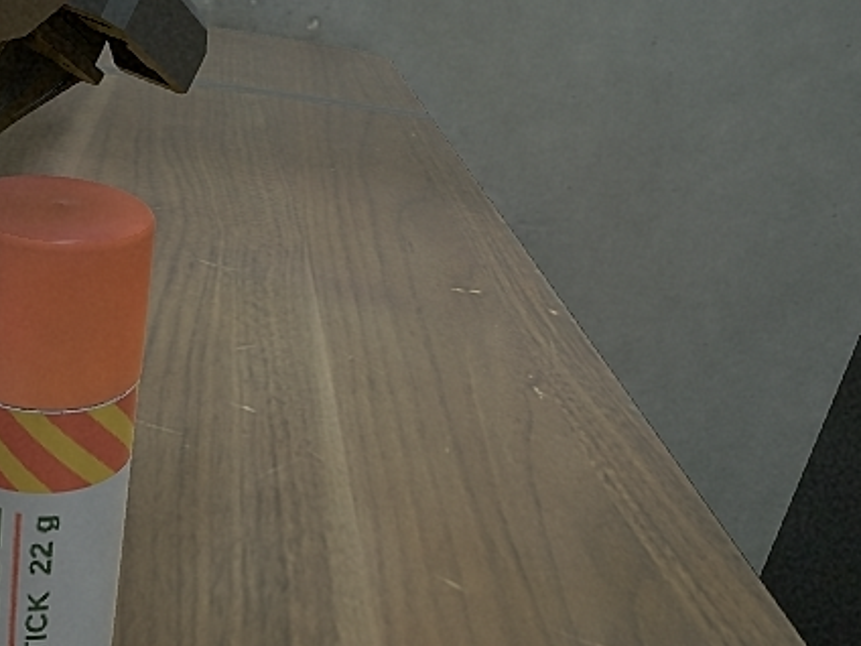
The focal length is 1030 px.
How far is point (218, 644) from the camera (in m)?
0.217
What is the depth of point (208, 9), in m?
0.896
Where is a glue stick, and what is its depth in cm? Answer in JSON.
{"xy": [57, 498], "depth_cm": 14.7}
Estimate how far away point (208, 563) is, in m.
0.240
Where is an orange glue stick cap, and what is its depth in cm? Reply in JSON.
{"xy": [21, 340], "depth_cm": 13.5}
